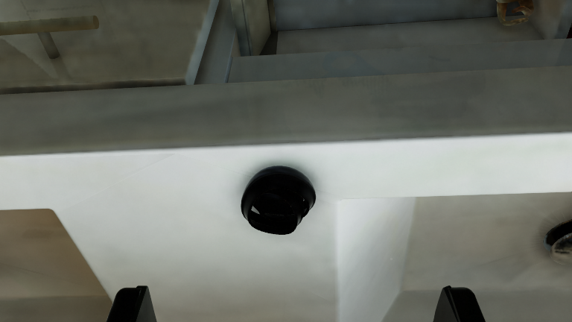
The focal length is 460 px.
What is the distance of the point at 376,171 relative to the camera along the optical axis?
0.287 m

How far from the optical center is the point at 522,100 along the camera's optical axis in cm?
28.7

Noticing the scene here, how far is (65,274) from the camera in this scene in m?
0.604

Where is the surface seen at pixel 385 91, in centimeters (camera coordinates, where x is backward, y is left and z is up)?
(-30.6, -6.5, 4.6)

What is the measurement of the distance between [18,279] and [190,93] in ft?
1.512

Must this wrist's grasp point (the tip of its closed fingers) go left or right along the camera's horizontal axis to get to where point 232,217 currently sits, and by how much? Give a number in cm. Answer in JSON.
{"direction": "left", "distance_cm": 3.9}

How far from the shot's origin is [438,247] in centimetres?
54.0

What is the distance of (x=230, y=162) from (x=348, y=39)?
0.810ft

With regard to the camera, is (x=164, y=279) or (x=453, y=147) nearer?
(x=453, y=147)

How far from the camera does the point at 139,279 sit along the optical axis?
0.379 meters

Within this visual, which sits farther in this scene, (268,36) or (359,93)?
(268,36)

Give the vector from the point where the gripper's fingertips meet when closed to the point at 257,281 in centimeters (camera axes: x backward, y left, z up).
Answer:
(-24.4, 2.5, -6.5)

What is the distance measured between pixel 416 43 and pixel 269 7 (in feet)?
0.505

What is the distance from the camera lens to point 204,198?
30.9cm

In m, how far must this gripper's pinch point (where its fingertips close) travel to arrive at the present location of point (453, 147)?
0.175

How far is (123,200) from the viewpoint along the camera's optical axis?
312 millimetres

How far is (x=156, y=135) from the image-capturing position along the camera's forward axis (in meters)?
0.291

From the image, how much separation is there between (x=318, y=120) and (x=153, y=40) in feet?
0.563

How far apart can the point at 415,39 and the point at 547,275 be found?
345mm

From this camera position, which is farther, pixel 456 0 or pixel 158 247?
pixel 456 0

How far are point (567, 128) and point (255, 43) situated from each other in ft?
0.920

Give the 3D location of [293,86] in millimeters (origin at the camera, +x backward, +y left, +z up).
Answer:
(-318, -5, 51)

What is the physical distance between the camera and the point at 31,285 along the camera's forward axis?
2.046 feet

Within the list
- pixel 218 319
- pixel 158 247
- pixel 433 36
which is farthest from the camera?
pixel 433 36

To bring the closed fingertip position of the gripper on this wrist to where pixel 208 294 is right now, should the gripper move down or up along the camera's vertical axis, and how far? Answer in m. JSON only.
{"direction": "down", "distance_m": 0.079}

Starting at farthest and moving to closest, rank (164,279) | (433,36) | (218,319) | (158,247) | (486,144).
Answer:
1. (433,36)
2. (218,319)
3. (164,279)
4. (158,247)
5. (486,144)

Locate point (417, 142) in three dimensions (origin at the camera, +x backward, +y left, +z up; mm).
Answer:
(-270, -76, 11)
